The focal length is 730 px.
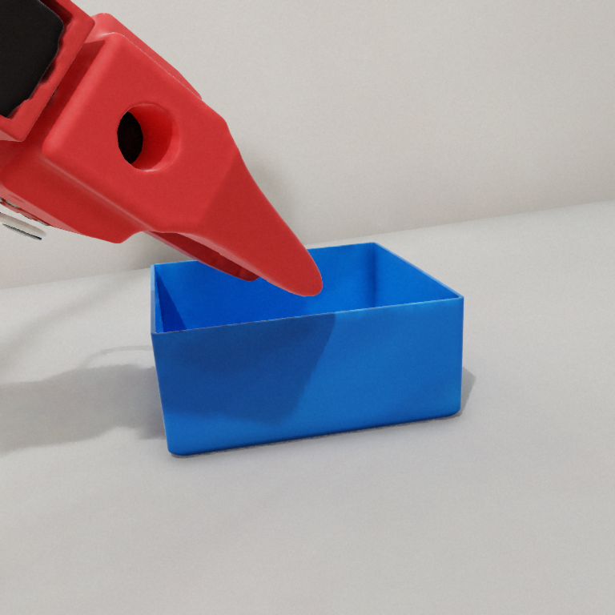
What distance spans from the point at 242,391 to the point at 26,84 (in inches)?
5.03

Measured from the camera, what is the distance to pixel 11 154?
16.3 centimetres

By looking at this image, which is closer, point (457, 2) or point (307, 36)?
point (307, 36)

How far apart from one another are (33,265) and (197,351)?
310mm

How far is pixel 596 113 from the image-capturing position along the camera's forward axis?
670 millimetres

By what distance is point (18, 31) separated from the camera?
14.3cm

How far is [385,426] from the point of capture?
261mm

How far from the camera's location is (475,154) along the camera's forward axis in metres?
0.63

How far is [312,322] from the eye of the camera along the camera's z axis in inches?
9.59

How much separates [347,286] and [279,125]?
237 millimetres

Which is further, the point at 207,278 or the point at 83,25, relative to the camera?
the point at 207,278

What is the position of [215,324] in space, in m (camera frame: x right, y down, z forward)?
(-0.043, 0.008, 0.347)

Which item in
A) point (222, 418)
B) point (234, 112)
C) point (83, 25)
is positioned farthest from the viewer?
point (234, 112)

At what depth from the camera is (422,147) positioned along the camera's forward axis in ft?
1.99

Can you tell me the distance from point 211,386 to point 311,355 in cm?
3.5

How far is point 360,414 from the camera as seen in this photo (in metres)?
0.26

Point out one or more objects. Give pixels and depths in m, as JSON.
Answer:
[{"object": "blue box", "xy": [297, 357], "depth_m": 0.246}]

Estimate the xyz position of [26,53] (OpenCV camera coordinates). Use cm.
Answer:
(-5.5, -5.0, 14.5)
